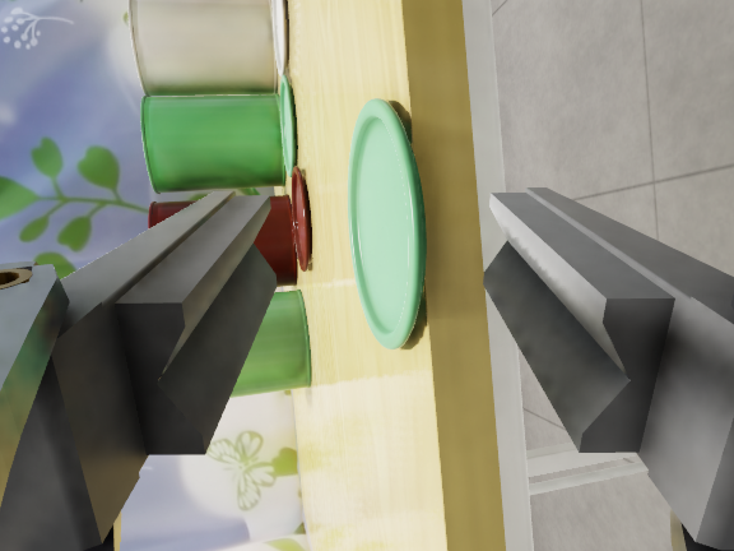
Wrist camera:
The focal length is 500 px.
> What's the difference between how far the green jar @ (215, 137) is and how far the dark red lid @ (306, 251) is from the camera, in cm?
Something like 12.1 cm.
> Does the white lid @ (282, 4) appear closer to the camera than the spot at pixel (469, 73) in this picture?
no
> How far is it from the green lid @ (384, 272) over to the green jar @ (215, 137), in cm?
About 38.7 cm.
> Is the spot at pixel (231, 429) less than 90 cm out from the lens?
yes
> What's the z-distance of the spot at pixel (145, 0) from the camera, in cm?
49.1 cm from the camera.
